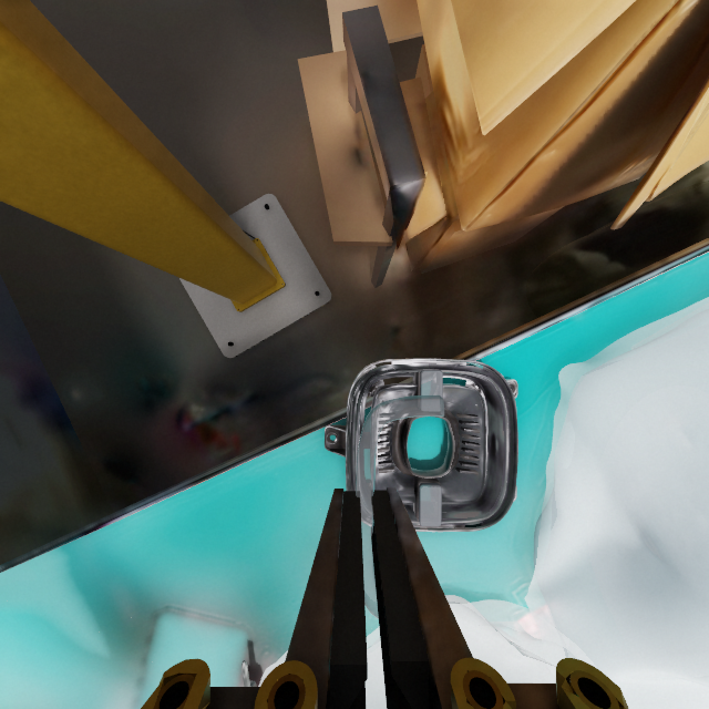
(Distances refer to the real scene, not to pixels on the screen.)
> What's the length of the vector from the point at column 573, row 82 to the point at column 522, row 167? Reply in plain English.
It's about 3.5 inches.
> What's the depth to the point at column 472, row 83? Reply in plain English.
The camera is 11.7 inches from the point at column 472, row 83.
> depth of the point at column 569, row 88
Reply in plain English.
Roughly 11.2 inches from the viewpoint.
> Could you estimate how far the point at column 660, row 109 is from the camera? Reply in plain English.
Somewhere near 12.9 inches.
> Can you tell how far the point at column 522, row 167 is from the camera? Reply in plain English.
Approximately 14.2 inches.
> How far into the scene is the point at column 353, row 392, counting from the camera? Reply in plain English.
7.2 inches, roughly.
> In this picture, how far from the camera is the point at column 573, row 82? Reply in plain English.
11.0 inches from the camera.
